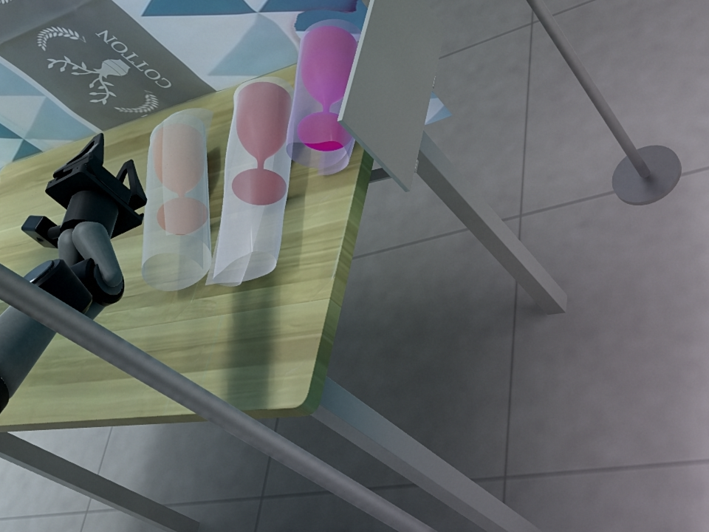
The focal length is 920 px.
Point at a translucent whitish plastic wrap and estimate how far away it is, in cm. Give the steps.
Location: (241, 259)
Edges: (224, 178), (287, 187)
Span in pixels = sqrt((287 - 224)^2 + (187 - 178)^2) = 64 px
True span: about 8.7 cm
Depth = focal length * true span / span in pixels = 920 * 8.7 / 64 = 125.1 cm
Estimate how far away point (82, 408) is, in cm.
132.0
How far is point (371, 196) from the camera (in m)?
2.362
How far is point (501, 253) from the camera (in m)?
1.685
